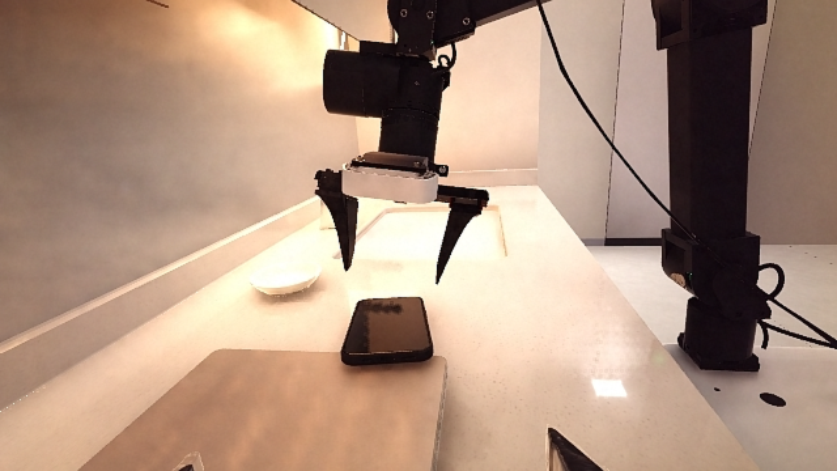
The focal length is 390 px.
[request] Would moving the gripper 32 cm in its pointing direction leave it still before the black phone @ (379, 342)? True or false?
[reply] False.
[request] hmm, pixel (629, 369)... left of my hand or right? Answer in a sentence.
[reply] To bring the tool in line with pixel (629, 369), nudge it right.
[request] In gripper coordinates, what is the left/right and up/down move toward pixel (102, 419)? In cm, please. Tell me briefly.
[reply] Go 24.4 cm left and 15.1 cm down.
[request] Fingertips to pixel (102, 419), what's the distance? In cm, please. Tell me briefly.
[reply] Distance from the fingertips to pixel (102, 419): 35.1 cm.
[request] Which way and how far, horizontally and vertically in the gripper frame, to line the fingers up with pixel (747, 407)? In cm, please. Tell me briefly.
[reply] Go 32.7 cm right and 16.8 cm down.
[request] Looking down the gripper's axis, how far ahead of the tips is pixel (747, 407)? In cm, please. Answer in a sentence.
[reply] The gripper's remaining advance to be level with pixel (747, 407) is 21.4 cm.
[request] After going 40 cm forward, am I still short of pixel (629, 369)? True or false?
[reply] False.
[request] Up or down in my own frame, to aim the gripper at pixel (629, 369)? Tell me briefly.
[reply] You'd move down.
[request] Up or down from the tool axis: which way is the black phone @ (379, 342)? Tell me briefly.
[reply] The gripper should go down.
